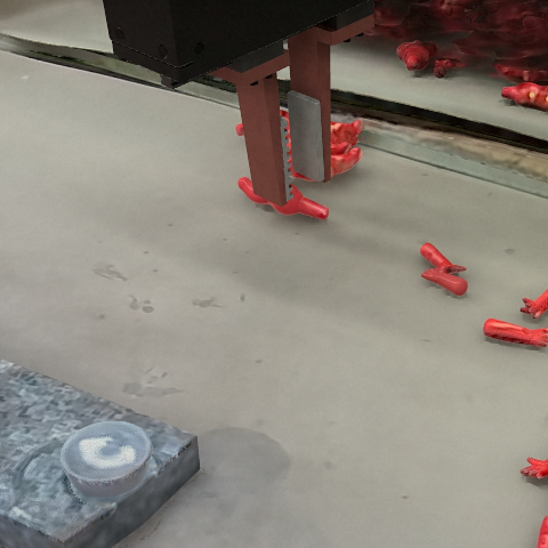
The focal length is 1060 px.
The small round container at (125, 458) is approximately 3 cm in width.
